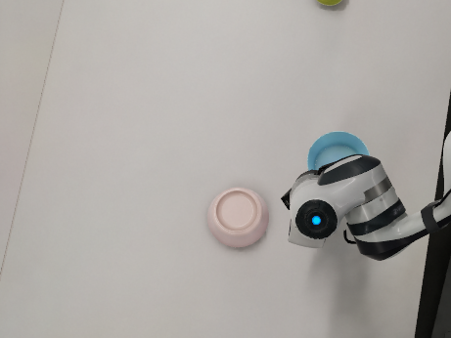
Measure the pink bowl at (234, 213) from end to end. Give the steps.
True span ≈ 11.8 cm
Edge pixels: (207, 217), (269, 217)
Apparent span = 269 - 207 = 62 px
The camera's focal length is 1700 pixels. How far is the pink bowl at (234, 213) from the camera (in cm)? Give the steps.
Distance = focal length · true span / apparent span = 1700 · 11.8 / 62 = 323.5 cm
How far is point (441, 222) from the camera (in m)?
2.82
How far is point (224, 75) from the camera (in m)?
3.38
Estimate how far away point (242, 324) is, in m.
3.22
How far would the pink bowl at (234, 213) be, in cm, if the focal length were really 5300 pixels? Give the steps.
Distance = focal length · true span / apparent span = 5300 · 11.8 / 62 = 1008.7 cm
